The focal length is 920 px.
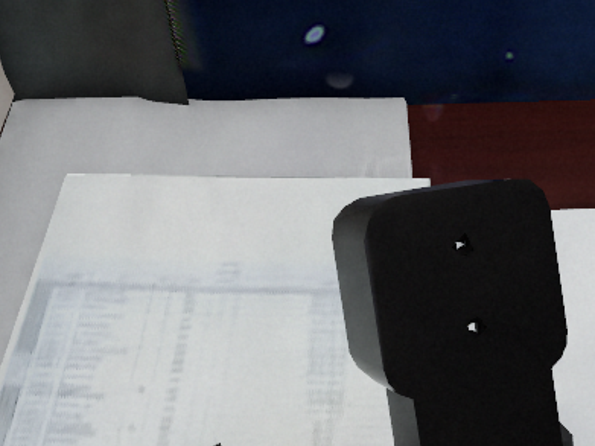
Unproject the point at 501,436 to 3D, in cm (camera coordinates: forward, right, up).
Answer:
(21.8, 4.9, -5.1)

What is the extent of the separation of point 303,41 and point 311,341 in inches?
7.29

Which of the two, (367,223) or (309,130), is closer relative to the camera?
(367,223)

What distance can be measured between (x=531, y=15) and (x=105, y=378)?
30.1 centimetres

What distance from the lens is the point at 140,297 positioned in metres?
0.460

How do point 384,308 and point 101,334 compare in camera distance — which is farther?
point 101,334

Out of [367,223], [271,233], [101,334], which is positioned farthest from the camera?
[271,233]

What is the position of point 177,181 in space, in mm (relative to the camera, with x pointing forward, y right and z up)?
(512, -67, 23)

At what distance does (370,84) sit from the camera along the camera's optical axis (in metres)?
0.549

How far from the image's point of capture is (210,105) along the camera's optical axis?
1.840ft

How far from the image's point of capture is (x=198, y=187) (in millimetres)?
508

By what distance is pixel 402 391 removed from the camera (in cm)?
21.2

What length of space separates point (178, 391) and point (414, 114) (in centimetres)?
22.7

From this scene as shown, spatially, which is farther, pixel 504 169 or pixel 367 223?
pixel 504 169

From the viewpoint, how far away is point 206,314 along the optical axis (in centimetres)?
45.1

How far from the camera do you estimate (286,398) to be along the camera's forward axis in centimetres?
41.8

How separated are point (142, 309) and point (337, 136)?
15.9cm

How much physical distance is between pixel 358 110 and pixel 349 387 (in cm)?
19.4

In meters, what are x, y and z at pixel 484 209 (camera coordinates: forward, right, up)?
(0.216, 0.044, 0.003)

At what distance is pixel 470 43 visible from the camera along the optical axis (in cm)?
52.6

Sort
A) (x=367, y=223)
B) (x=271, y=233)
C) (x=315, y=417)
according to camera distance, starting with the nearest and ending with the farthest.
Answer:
(x=367, y=223), (x=315, y=417), (x=271, y=233)

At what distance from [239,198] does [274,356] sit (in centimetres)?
10.5

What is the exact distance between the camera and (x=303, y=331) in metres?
0.441
